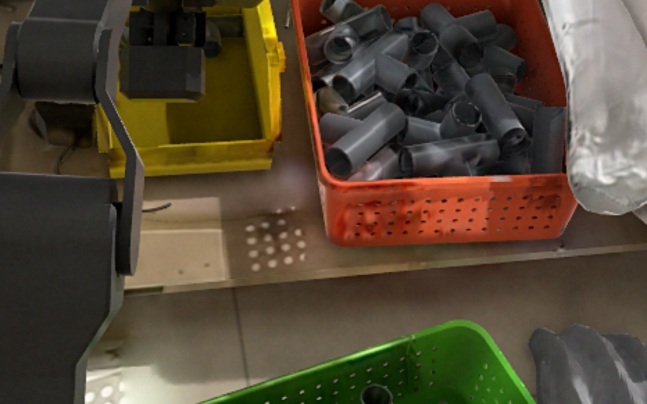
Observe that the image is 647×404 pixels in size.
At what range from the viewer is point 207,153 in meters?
0.907

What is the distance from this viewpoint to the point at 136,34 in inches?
35.34

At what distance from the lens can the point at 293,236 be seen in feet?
2.944

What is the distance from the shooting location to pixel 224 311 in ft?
3.027

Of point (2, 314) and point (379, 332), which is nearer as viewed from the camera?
point (2, 314)

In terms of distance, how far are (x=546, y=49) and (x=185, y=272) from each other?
0.351 meters

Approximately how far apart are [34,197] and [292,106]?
49.7cm

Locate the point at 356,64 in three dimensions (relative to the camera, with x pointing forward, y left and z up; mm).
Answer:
(941, -26, 111)

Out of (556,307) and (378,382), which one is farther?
(556,307)

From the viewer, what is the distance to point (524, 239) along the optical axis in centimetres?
90.5

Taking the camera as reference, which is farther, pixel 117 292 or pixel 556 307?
pixel 556 307

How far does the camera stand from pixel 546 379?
2.893 feet

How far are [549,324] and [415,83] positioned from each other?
0.222 metres

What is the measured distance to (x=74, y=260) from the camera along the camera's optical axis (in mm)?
524

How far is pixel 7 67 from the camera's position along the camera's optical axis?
1.788 ft

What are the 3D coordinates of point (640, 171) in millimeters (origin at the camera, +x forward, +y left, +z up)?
(809, -219, 21)

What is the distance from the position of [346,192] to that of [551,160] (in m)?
0.183
